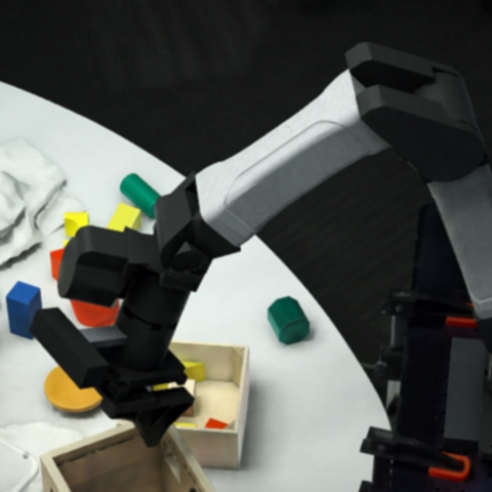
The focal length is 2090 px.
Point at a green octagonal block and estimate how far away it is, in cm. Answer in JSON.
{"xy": [291, 314], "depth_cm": 239.4}
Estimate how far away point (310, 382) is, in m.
2.369
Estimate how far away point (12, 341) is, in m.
2.411
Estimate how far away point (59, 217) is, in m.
2.557
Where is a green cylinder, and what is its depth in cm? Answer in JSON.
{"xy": [134, 192], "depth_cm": 256.3}
